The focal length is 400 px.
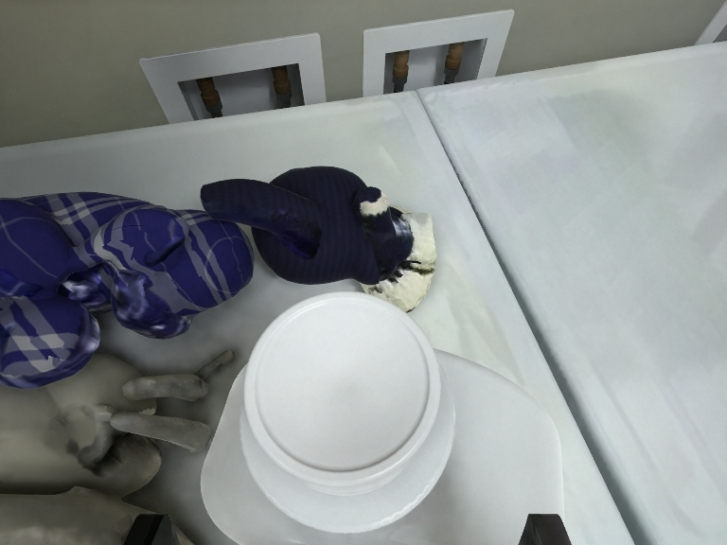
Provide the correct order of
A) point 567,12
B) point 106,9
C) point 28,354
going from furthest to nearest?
point 567,12
point 106,9
point 28,354

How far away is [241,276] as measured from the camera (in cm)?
38.6

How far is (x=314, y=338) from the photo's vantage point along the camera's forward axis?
0.099 m

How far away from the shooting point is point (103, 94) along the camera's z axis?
0.623m

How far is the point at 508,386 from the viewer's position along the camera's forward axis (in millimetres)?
159

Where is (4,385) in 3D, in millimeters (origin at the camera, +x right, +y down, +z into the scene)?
(-267, 84, 295)

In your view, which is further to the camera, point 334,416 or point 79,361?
point 79,361

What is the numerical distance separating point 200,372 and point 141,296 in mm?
98

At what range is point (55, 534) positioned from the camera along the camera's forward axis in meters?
0.236

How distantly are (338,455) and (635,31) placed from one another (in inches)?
41.30

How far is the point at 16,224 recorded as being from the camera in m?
0.285

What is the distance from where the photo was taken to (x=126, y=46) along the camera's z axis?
578 mm

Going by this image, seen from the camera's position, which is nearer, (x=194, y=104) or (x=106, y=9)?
(x=106, y=9)

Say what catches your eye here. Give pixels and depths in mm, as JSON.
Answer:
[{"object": "navy cloth", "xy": [343, 244], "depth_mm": 373}]

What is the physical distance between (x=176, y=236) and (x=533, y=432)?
289mm

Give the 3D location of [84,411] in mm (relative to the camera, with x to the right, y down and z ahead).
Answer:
(-208, 104, 297)

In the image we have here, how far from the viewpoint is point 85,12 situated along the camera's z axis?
53.1 centimetres
